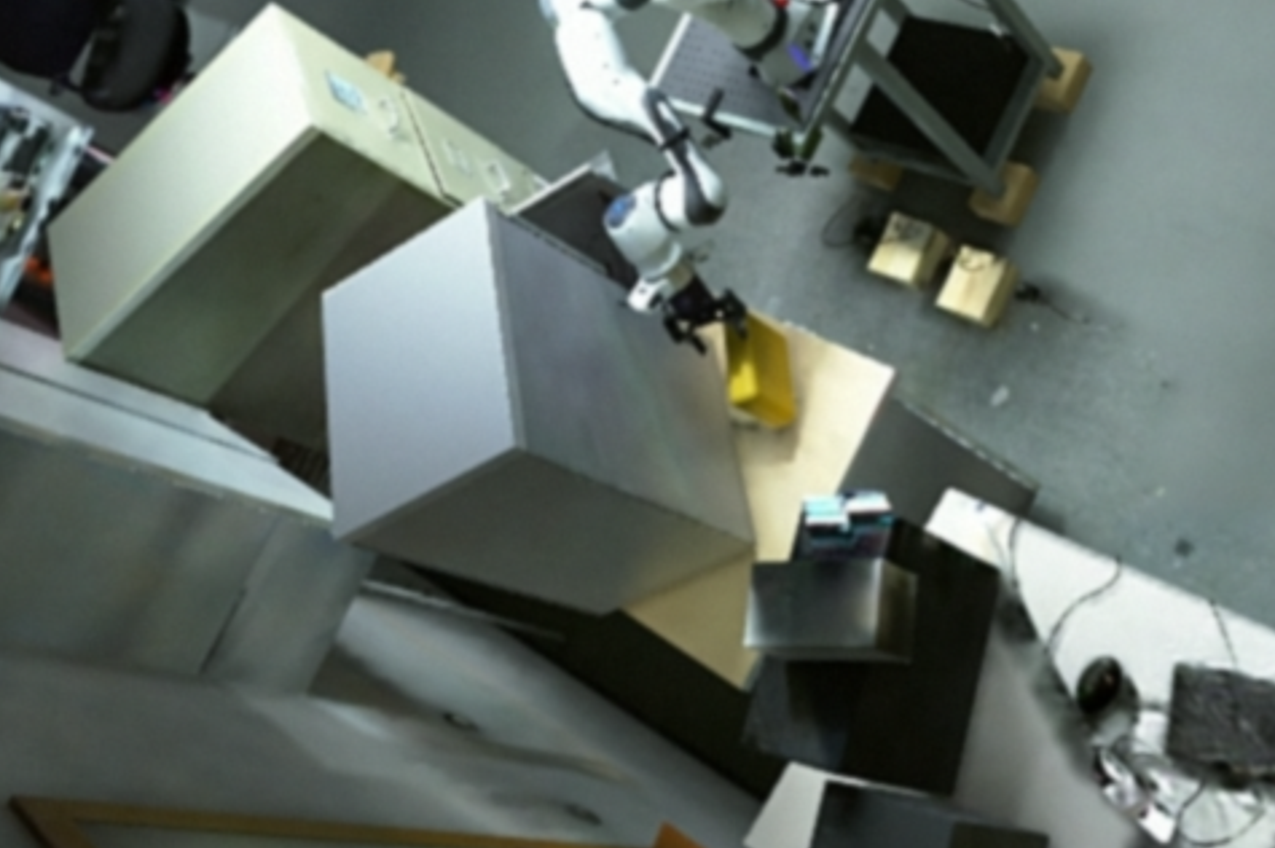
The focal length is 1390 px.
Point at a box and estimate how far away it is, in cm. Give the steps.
Pixel: (871, 607)
Edge pixels: (748, 607), (914, 610)
Span in pixels = √((914 − 748)² + (610 − 607)²) = 166 px
Physical span ≈ 25.0 cm
Distance from the camera = focal length × physical span ÷ span in pixels = 1390 × 25.0 ÷ 166 = 209.3 cm
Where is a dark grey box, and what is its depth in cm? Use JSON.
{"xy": [913, 846], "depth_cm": 201.5}
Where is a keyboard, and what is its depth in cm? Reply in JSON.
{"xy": [1211, 733], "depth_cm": 219.2}
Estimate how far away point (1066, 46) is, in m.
3.71
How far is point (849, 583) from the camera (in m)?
2.05
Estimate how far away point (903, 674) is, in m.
2.21
